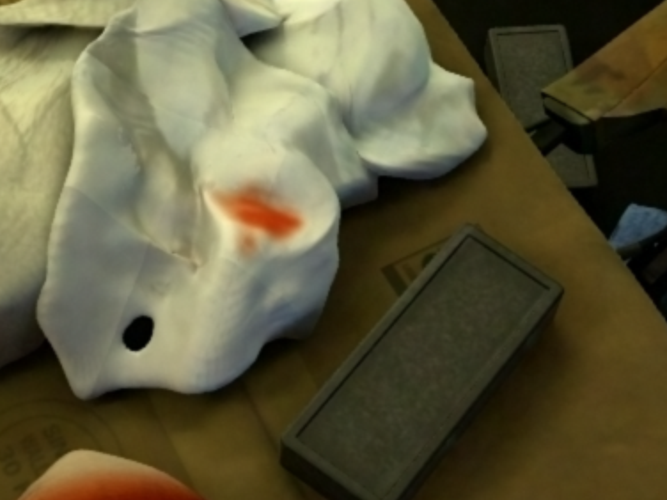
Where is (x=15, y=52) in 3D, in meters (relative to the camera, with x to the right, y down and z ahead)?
(-0.134, -0.084, 0.700)

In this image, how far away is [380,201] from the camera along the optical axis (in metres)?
0.72

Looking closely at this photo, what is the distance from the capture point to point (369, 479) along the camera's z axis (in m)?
0.63

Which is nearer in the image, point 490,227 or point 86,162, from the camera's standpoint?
point 86,162

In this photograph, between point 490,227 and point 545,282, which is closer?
point 545,282

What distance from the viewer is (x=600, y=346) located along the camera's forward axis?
0.69 meters

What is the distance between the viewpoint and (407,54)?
2.341 feet

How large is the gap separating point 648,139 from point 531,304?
0.42 metres

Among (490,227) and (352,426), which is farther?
(490,227)

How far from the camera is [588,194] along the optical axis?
3.329ft

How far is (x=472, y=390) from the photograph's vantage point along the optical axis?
647 millimetres

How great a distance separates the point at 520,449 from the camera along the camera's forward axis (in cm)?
66.7

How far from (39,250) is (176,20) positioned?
0.382ft

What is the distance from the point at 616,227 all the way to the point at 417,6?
0.28 meters

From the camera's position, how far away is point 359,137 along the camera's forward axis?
0.71 m

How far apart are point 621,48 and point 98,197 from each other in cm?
33.8

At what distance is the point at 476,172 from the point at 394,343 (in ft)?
0.37

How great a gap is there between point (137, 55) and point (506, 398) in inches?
8.29

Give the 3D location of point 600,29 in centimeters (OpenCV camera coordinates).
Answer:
(18.3, -15.2, 110.5)

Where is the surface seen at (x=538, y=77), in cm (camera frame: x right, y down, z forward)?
(13.3, -11.3, 104.8)

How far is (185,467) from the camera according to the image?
0.66 m
